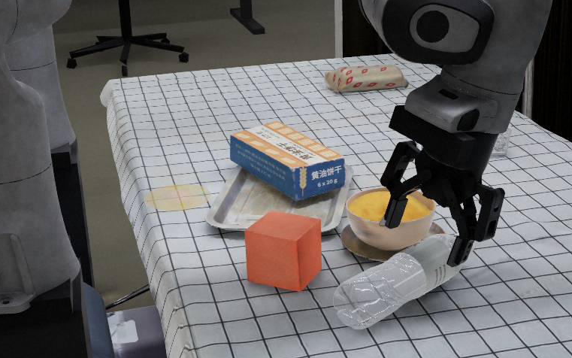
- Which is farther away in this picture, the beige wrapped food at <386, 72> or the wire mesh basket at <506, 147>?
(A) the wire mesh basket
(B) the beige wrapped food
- B
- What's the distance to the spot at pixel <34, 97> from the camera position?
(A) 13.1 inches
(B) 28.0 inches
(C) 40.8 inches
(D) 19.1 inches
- C
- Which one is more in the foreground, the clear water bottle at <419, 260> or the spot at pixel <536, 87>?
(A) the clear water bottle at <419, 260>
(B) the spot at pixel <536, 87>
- A
